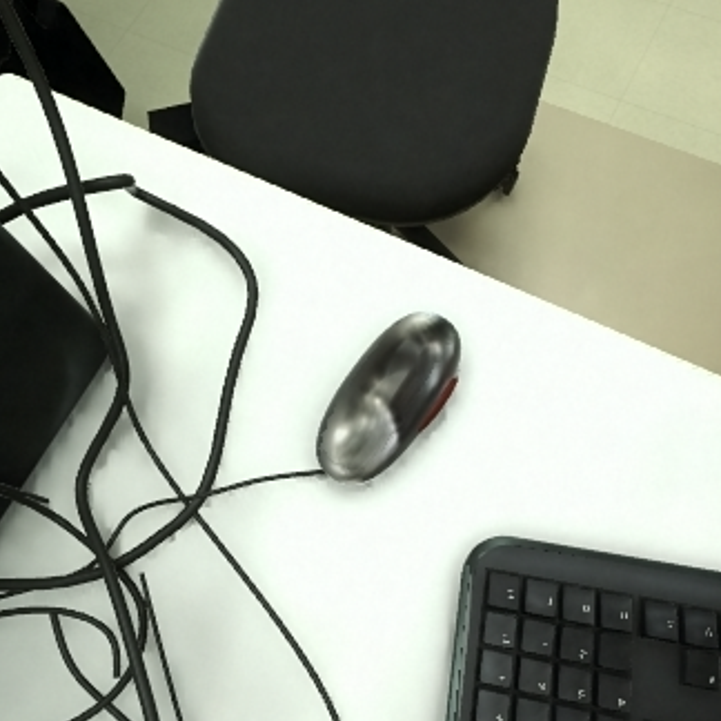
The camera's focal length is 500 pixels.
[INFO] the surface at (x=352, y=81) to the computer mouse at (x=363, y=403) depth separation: 0.466 metres
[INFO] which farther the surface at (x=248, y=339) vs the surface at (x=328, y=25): the surface at (x=328, y=25)
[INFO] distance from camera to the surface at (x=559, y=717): 0.208 metres
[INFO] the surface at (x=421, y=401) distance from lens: 0.278 metres
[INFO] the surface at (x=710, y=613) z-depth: 0.232 metres
